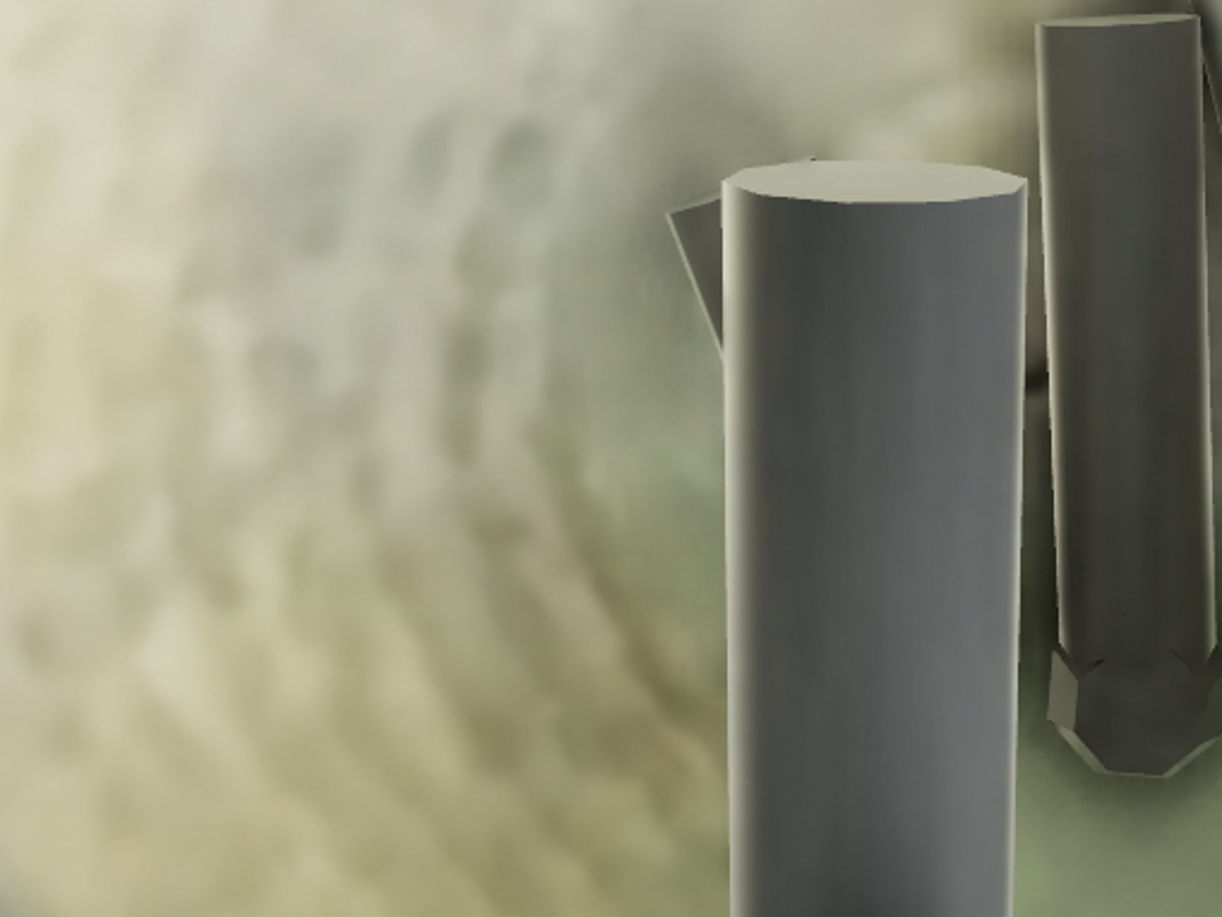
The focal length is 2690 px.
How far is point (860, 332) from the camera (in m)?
0.094
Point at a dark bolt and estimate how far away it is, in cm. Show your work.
Location: (1129, 382)
Edge pixels: (1126, 14), (1140, 775)
Span in the image = √((1140 - 1126)² + (775 - 14)²) = 761 px
Real span ≈ 7.5 cm
Depth = focal length × real span / span in the image = 2690 × 7.5 / 761 = 26.5 cm
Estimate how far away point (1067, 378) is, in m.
0.263
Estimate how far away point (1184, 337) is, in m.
0.262
